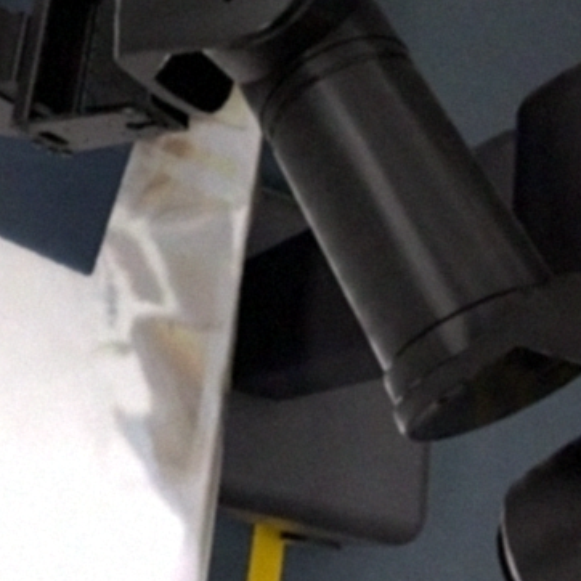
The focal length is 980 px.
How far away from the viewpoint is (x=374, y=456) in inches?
57.96

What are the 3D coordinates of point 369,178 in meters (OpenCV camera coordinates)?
(0.031, -0.045, 0.394)

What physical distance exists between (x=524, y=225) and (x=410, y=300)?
0.52 meters

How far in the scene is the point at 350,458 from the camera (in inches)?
57.08

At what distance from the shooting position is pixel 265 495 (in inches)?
54.10

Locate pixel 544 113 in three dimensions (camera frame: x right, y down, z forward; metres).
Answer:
(0.221, -0.157, 0.882)

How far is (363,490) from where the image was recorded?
1.45 meters

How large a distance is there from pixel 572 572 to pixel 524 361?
3.12 inches

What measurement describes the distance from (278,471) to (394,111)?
1033 millimetres

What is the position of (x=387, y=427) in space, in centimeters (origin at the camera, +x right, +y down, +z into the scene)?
(13.9, 19.9, 149.5)

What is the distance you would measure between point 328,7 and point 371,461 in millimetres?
1124

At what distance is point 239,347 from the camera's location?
1293 mm

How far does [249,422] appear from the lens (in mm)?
1375

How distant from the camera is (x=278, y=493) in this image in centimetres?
138.2

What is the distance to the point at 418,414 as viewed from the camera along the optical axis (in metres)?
0.37

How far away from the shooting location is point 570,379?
414mm
